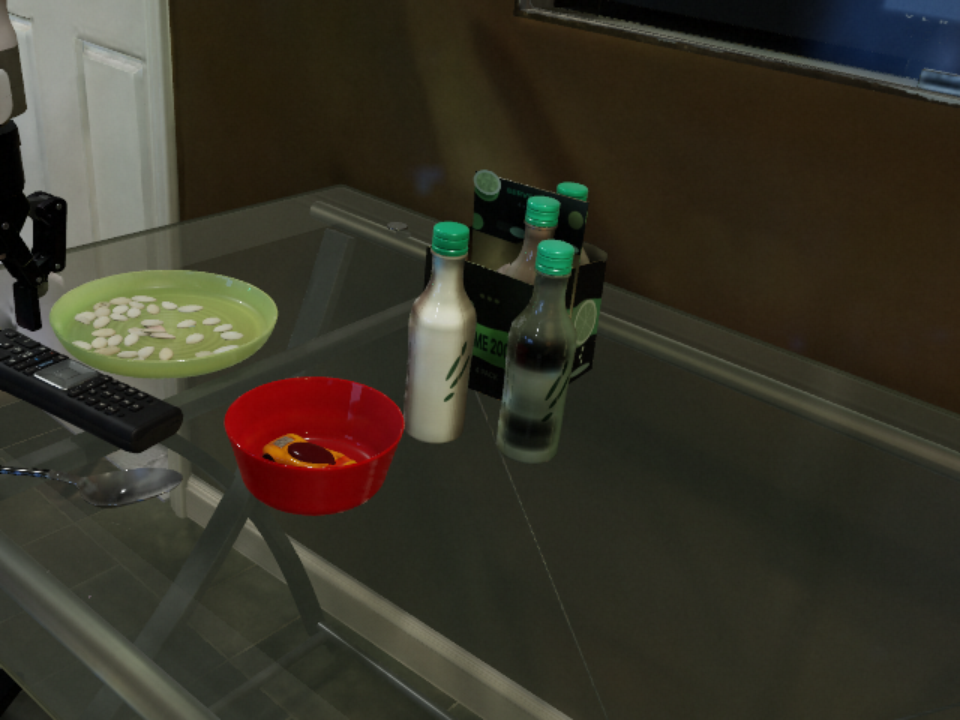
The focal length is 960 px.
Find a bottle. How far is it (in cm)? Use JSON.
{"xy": [549, 366], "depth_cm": 66.9}
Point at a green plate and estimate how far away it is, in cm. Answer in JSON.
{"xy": [245, 309], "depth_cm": 88.3}
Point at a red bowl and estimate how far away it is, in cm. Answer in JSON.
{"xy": [374, 426], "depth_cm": 69.0}
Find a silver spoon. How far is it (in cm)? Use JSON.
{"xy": [111, 489], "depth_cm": 63.0}
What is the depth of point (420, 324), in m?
0.679
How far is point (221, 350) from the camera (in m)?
0.806
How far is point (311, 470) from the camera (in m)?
0.594
